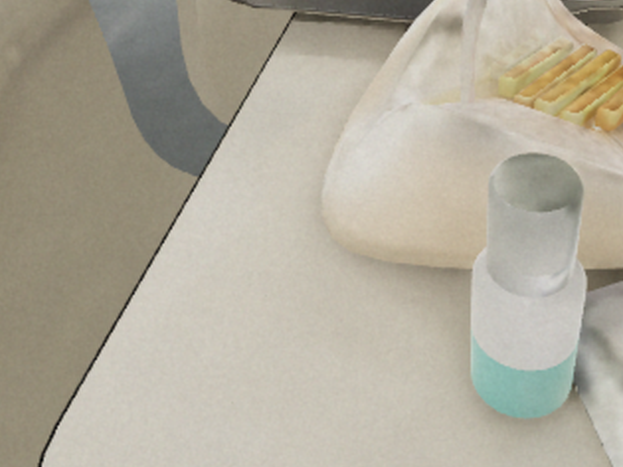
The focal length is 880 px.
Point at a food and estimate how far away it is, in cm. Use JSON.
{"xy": [538, 68], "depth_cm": 39.8}
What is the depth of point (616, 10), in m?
0.474
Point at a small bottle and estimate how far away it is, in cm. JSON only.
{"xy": [533, 353], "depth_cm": 29.1}
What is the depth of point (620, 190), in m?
0.321
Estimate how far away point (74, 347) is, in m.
0.744
